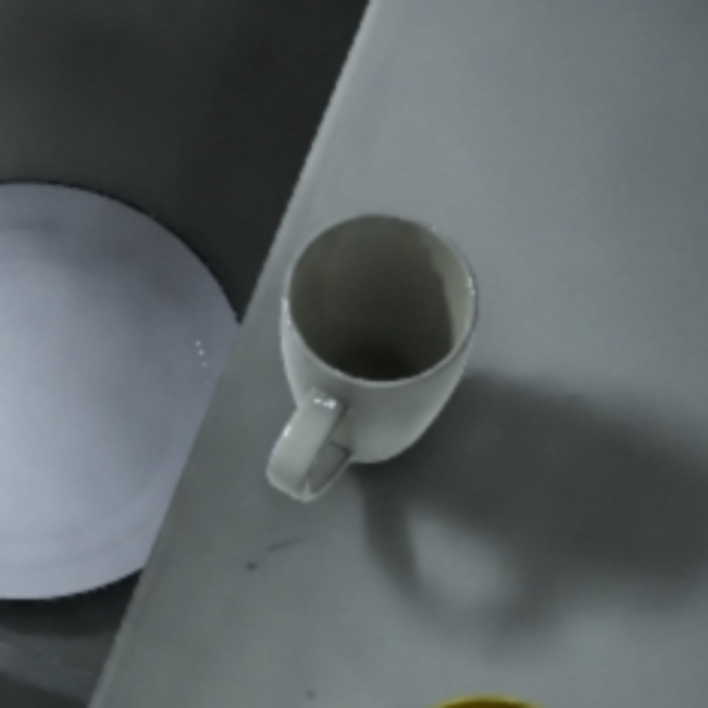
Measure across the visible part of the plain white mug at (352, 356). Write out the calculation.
Actual size: about 6.6 cm
Opposite edges: (282, 350), (462, 366)
Size in the image = sqrt((462 - 282)^2 + (366 - 350)^2) = 181 px
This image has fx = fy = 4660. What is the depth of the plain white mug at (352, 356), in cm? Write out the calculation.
Distance = focal length * actual size / size in the image = 4660 * 6.6 / 181 = 169.9 cm
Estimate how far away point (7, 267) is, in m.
2.028
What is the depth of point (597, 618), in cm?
175.8
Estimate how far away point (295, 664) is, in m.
1.757
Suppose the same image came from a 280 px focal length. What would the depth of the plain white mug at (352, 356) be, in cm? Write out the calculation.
Distance = focal length * actual size / size in the image = 280 * 6.6 / 181 = 10.2 cm
